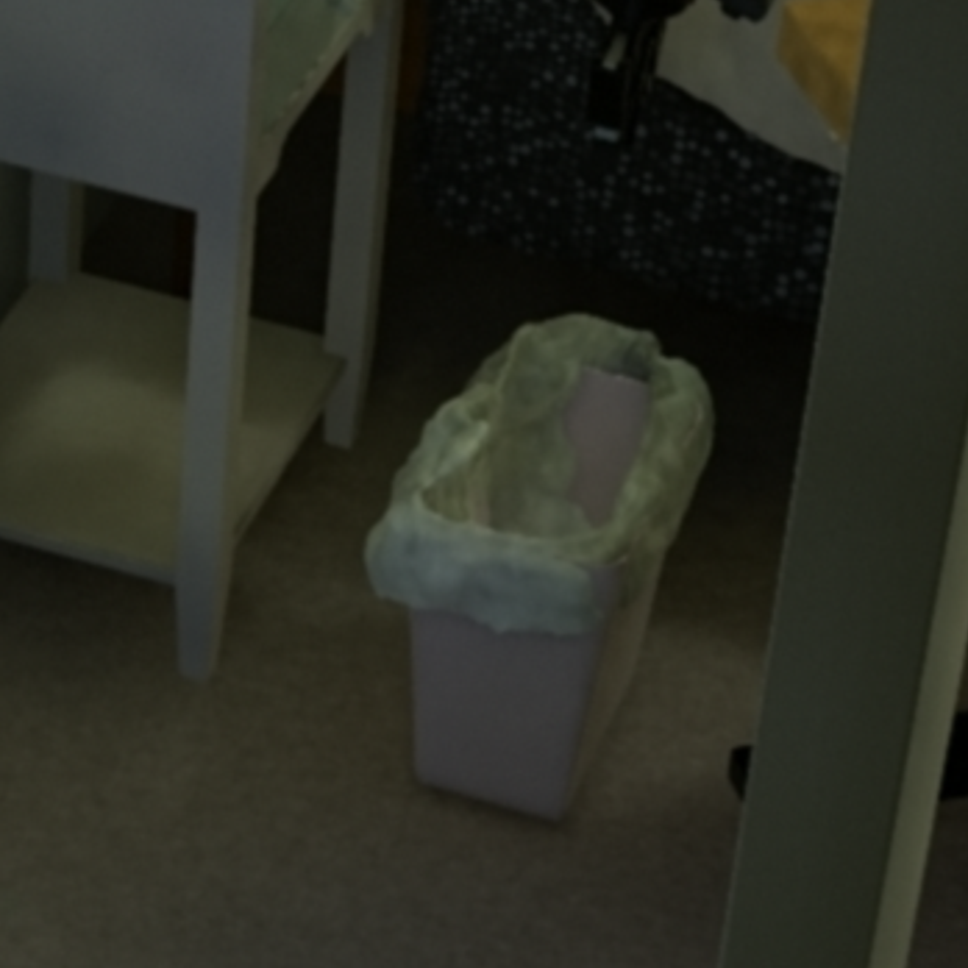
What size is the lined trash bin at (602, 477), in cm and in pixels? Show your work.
Physical size: about 37.3 cm
Opposite edges: (437, 786), (599, 320)
Apparent size = sqrt((599 - 437)^2 + (786 - 320)^2) = 493 px
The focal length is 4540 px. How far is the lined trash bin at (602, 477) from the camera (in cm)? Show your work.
Distance from the camera = focal length * physical size / apparent size = 4540 * 37.3 / 493 = 343.5 cm
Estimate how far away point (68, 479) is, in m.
3.564
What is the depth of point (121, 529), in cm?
351.7
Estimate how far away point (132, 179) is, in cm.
328.3
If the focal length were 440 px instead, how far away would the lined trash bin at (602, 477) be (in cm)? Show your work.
Distance from the camera = focal length * physical size / apparent size = 440 * 37.3 / 493 = 33.3 cm
